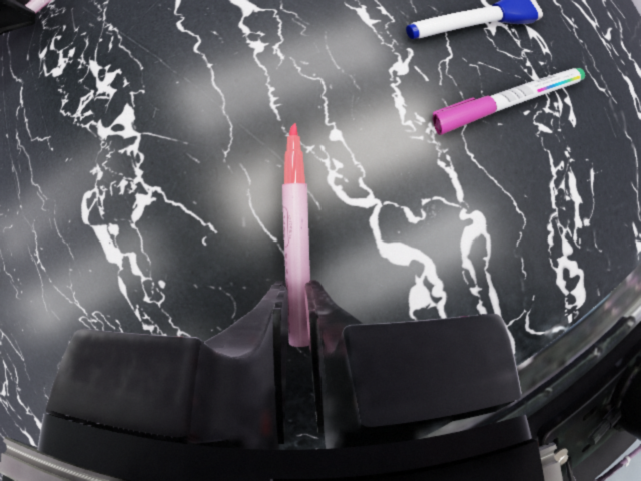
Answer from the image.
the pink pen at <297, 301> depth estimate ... 14.2 cm
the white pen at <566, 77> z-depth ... 15.8 cm
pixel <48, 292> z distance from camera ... 16.2 cm
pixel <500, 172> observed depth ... 17.0 cm
